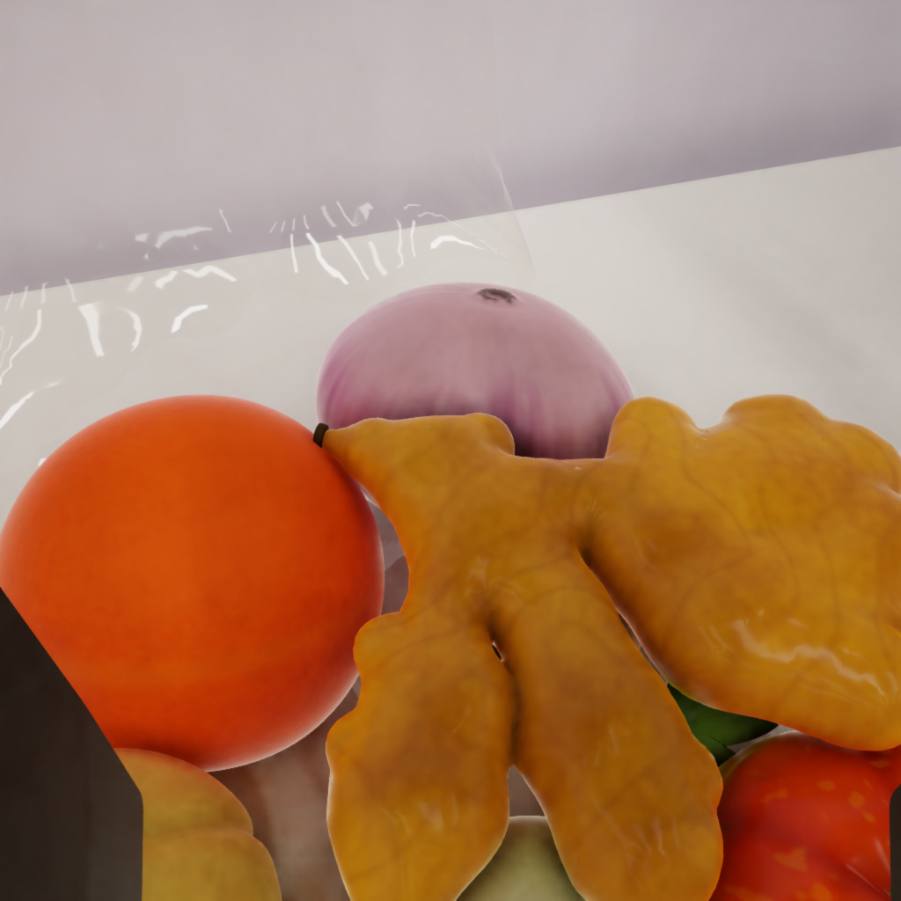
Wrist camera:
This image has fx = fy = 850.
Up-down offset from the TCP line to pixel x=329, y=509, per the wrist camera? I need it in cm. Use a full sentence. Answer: To bring the jaws onto pixel x=329, y=509 vertically in the wrist view, the gripper should travel 3.2 cm up.
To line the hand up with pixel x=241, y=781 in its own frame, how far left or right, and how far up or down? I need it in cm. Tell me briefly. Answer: Move 5.3 cm to the left and 3.0 cm down.
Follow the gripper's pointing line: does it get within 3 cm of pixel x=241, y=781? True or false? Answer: false
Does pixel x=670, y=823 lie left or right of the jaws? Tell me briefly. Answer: To reach pixel x=670, y=823, the hand has to go right.
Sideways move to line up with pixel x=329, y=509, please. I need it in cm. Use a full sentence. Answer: The lateral move that lines the hand up with pixel x=329, y=509 is 2.9 cm to the left.
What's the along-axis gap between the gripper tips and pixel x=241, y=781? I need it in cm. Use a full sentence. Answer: The fingertips would draw level with pixel x=241, y=781 after a forward move of 10.6 cm.
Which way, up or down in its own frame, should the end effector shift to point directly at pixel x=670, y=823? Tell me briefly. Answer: It's down in the gripper's frame.
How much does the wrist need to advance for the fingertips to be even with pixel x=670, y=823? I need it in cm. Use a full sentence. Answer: The forward distance from the fingertips along the tool axis to pixel x=670, y=823 is 3.4 cm.
